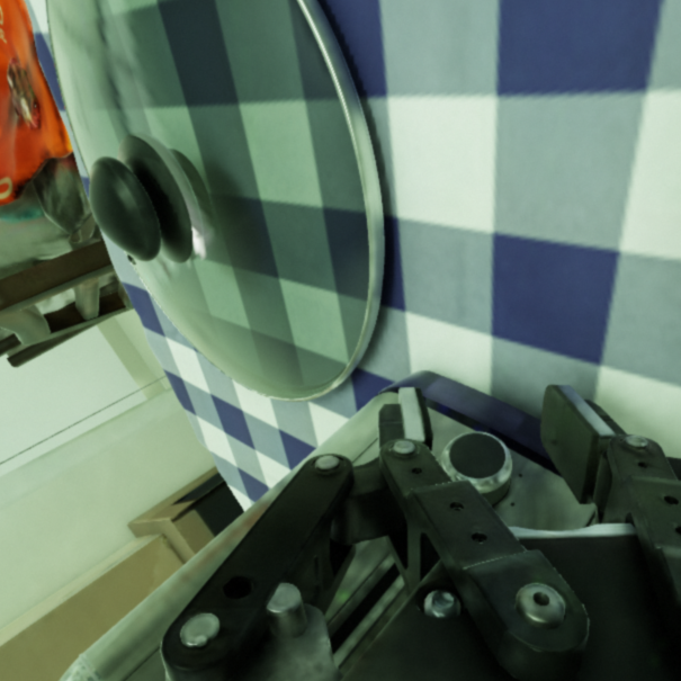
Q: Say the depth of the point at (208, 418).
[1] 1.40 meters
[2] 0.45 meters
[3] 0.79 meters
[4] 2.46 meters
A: [2] 0.45 meters
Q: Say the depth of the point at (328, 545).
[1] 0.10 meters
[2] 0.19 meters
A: [1] 0.10 meters
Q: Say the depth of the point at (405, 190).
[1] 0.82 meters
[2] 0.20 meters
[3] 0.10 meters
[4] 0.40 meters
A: [2] 0.20 meters
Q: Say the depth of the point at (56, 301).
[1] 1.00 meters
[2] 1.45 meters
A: [1] 1.00 meters
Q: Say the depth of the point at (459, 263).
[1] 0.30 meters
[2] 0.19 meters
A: [2] 0.19 meters
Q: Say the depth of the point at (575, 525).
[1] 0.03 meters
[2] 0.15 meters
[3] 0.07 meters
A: [2] 0.15 meters
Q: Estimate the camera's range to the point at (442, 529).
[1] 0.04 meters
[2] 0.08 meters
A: [2] 0.08 meters
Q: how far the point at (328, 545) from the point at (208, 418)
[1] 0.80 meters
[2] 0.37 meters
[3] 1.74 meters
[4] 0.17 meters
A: [2] 0.37 meters
